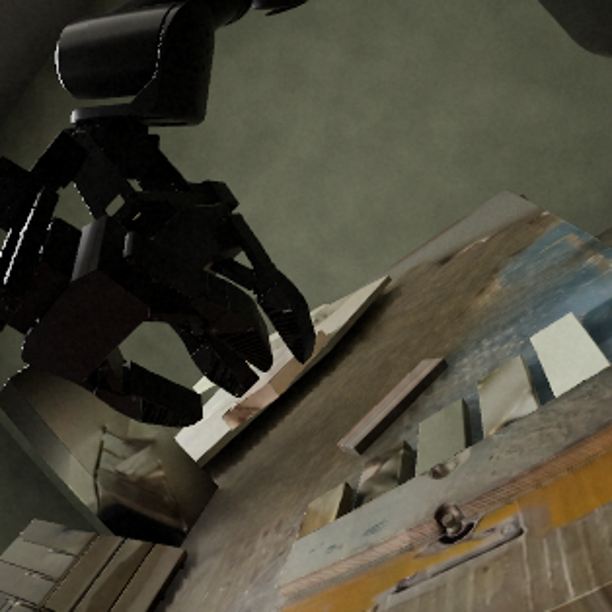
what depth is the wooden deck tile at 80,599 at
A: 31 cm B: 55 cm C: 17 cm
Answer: B
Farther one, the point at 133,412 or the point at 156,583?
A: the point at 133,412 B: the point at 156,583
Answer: B
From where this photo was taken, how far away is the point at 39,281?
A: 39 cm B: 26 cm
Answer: B
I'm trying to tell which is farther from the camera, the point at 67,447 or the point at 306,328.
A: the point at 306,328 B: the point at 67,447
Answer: B
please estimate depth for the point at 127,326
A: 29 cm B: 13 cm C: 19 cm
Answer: A
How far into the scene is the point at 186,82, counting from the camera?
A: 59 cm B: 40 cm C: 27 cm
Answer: B
